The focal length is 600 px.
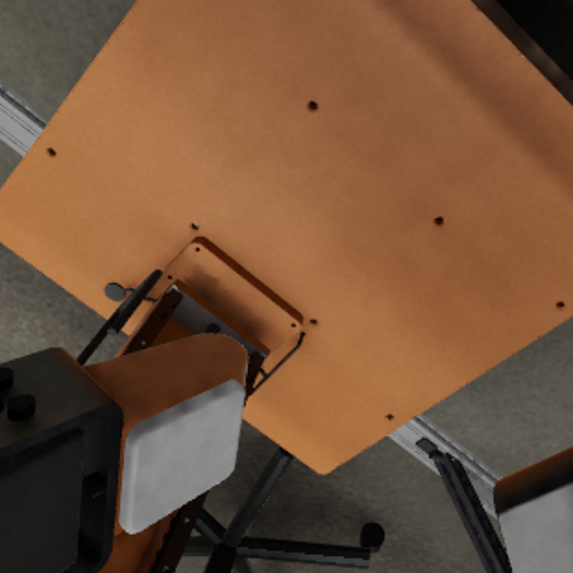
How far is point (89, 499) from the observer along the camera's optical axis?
12.7 cm

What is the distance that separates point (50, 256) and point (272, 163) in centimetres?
33.3

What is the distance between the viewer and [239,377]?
0.133m

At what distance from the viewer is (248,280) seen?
0.746 meters

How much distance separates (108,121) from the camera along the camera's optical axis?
676 millimetres

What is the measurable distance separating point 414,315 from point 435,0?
14.72 inches

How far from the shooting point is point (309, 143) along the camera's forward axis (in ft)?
2.048

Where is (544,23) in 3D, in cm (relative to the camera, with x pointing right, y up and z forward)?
(36.4, 37.0, 74.1)

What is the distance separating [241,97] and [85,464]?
54.0 cm

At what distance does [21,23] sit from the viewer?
0.974 metres

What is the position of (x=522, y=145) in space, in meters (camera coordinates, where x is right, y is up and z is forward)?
(0.239, 0.143, 0.559)

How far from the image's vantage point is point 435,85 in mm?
546

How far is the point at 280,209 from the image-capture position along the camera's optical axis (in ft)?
2.254

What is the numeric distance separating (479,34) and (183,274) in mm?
446

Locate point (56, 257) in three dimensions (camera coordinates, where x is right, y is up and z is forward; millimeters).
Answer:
(-277, 49, 822)

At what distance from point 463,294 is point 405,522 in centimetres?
96.1

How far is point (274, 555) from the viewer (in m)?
1.473
